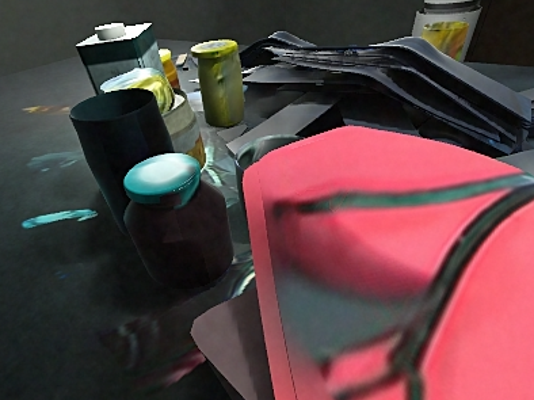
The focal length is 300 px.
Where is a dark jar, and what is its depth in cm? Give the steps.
Location: (175, 236)
Endpoints: (139, 253), (228, 220)
Apparent size = √((228 − 139)² + (253 − 220)²) = 95 px
True size ≈ 7.7 cm
Distance from the camera = focal length × true size / apparent size = 300 × 7.7 / 95 = 24.3 cm
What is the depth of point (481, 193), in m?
0.17
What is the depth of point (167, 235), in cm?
22.2
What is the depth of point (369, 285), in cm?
14.7
